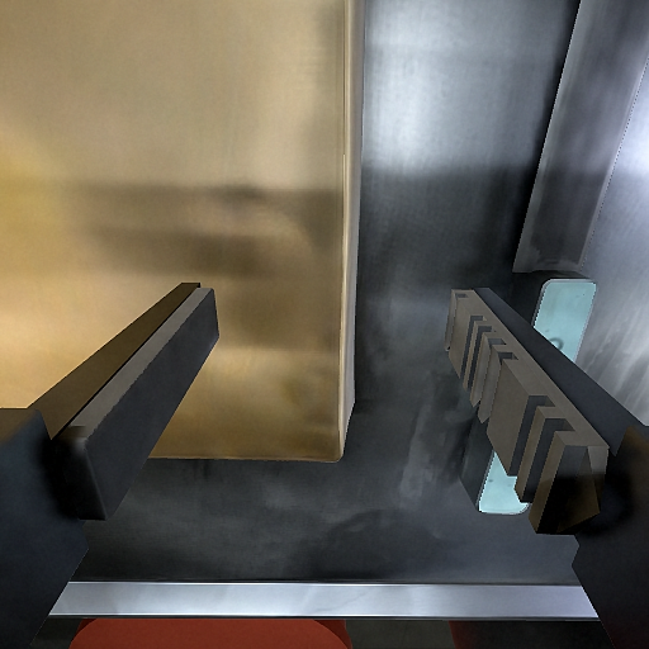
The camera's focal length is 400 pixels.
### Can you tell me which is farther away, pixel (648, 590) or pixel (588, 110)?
Pixel (588, 110), by depth.

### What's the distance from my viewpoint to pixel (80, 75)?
That's 8.6 centimetres.

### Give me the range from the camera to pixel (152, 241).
Approximately 10.5 centimetres.

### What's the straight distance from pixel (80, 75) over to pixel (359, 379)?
14.6 centimetres or so.

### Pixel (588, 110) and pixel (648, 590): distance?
That's roughly 14.5 centimetres.

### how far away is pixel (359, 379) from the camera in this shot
It's about 18.9 centimetres away.

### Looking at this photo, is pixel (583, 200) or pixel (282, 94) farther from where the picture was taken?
Pixel (583, 200) lies farther out.

